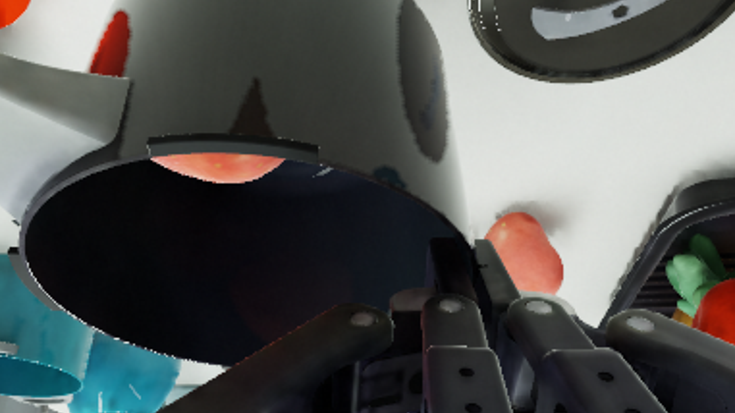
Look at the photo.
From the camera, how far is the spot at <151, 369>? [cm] Looks like 60.1 cm.
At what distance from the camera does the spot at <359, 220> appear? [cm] Its depth is about 22.8 cm.
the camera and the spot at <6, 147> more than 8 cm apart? Yes
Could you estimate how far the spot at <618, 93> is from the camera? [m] That's 0.315 m.
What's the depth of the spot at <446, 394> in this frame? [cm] 9.2 cm.
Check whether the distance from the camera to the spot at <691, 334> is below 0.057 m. No
